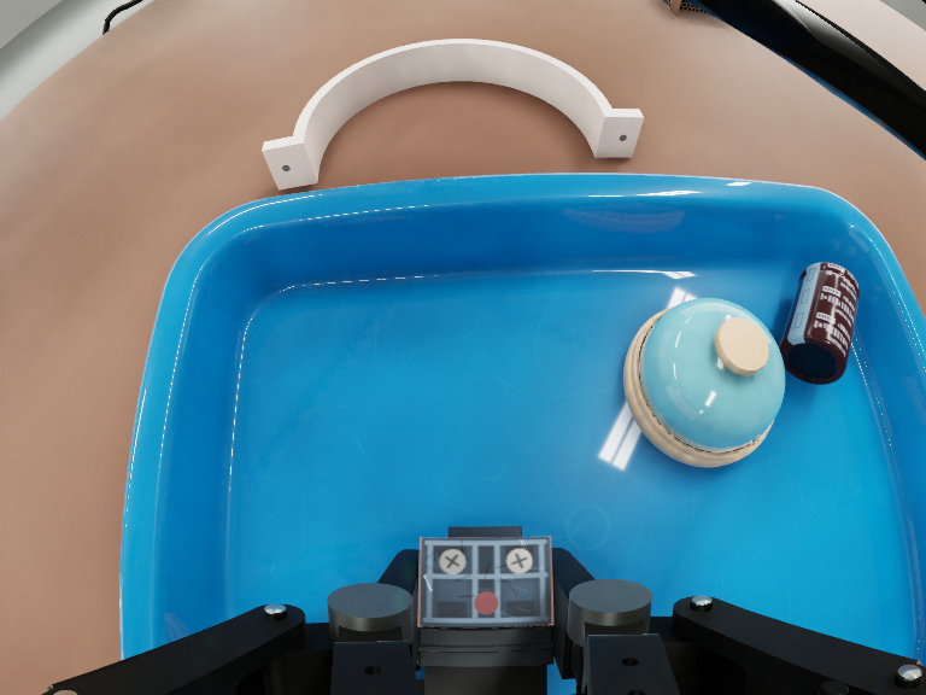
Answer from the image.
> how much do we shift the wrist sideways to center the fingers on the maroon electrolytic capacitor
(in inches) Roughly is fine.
5 inches to the right.
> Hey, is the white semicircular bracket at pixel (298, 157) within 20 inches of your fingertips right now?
Yes.
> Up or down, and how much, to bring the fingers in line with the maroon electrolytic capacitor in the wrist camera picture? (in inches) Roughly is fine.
3 inches up.
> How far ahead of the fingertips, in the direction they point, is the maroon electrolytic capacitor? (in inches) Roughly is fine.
1 inch.
